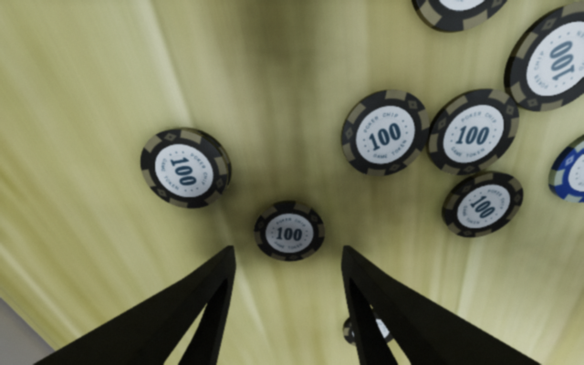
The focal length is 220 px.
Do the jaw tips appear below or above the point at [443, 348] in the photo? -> above
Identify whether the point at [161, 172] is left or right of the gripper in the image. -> left
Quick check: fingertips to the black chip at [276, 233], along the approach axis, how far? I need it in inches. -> 0.6 inches
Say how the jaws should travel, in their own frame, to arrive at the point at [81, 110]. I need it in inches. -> 3.7 inches to the left, then 2.6 inches up, then 0.8 inches forward
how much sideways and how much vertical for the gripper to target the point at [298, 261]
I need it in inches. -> 0.2 inches to the right, then 0.9 inches down
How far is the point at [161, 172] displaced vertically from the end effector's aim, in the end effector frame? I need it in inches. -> 1.6 inches up
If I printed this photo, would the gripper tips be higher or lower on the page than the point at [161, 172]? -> lower
